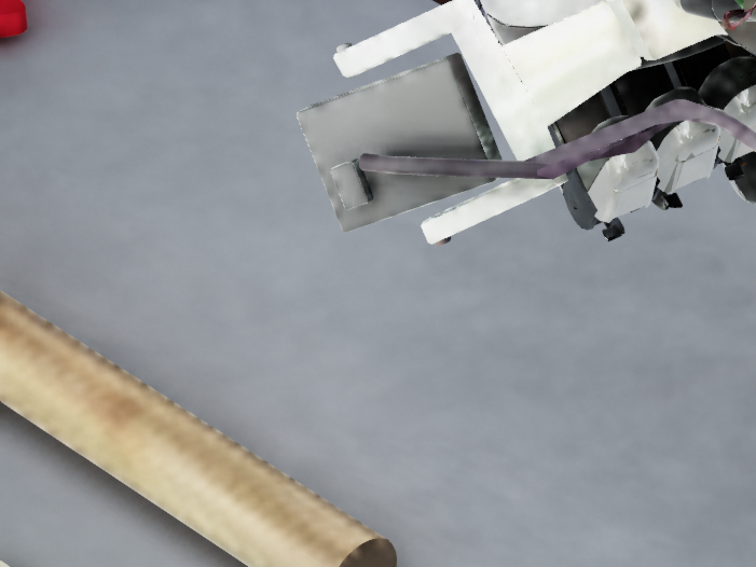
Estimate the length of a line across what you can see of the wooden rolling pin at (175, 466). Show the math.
Real size ~ 2.6 cm
Edges: (153, 502), (204, 422)
Apparent size = sqrt((204 - 153)**2 + (502 - 422)**2) = 95 px
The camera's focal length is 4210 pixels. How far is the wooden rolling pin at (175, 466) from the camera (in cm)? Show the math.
Depth = focal length * real size / apparent size = 4210 * 2.6 / 95 = 115.2 cm
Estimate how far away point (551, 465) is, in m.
1.167
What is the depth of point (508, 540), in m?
1.142
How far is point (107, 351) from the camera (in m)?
1.208
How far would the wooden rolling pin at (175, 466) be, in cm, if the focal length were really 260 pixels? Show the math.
Depth = focal length * real size / apparent size = 260 * 2.6 / 95 = 7.1 cm
